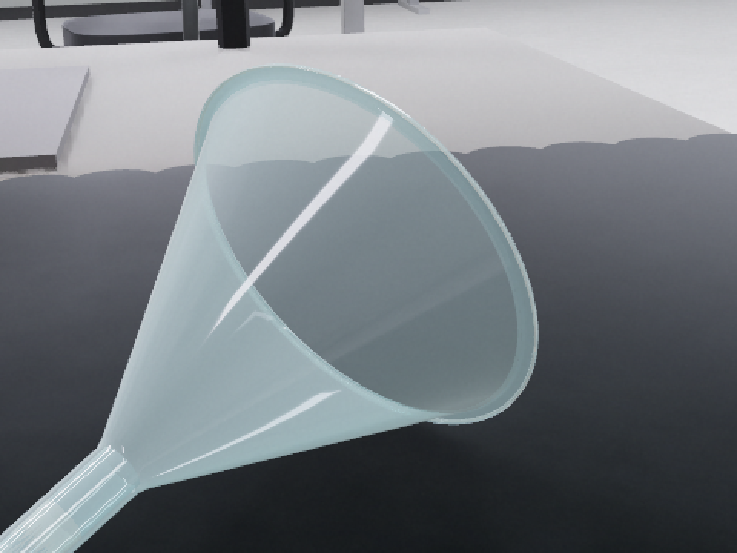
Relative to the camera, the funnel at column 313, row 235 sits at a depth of 8.3 inches.
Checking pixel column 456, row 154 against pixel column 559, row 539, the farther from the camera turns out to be pixel column 456, row 154.
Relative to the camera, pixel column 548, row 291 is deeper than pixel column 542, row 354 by 1.8 inches.
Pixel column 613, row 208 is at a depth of 17.3 inches.
